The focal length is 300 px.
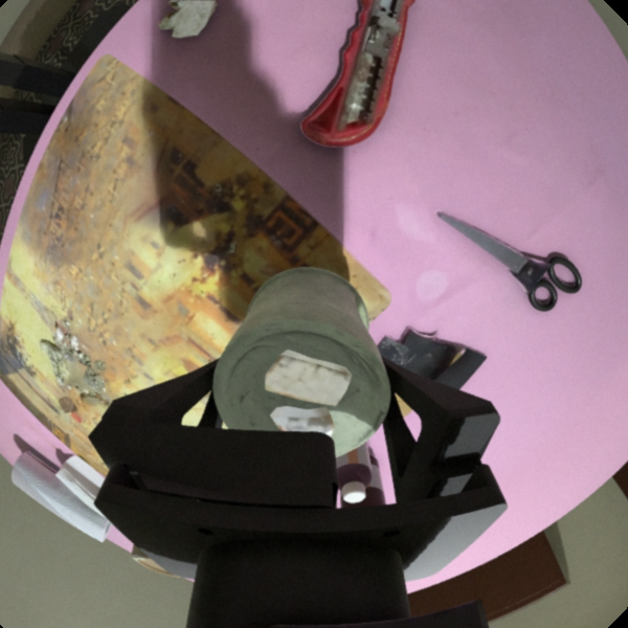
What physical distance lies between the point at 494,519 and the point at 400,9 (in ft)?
0.910

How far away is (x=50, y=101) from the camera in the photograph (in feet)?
1.610

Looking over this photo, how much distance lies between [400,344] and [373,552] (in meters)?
0.200

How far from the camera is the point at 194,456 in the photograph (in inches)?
2.58

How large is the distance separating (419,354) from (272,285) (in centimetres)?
14.5

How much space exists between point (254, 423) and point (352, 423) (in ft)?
0.154

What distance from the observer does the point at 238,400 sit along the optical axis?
0.132 m

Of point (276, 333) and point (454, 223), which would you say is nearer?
point (276, 333)

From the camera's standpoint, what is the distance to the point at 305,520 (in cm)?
5.1

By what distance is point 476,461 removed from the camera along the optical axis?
83 mm

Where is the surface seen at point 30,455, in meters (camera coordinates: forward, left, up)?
(0.328, 0.520, -0.262)

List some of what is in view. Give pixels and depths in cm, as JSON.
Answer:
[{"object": "red utility knife", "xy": [369, 82], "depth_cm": 15.3}, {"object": "pale angular chunk", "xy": [196, 17], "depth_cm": 12.7}, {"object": "black-handled scissors", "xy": [530, 268], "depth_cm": 20.8}, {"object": "small off-white block", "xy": [297, 379], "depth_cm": 11.7}]

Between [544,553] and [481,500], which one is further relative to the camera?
[544,553]

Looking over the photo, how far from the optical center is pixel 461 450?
8.2 centimetres

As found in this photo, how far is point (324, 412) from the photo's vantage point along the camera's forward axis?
131 mm

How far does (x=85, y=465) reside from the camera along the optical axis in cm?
33.0

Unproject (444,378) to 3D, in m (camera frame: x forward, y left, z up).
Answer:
(0.255, -0.121, -0.059)

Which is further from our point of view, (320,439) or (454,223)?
(454,223)
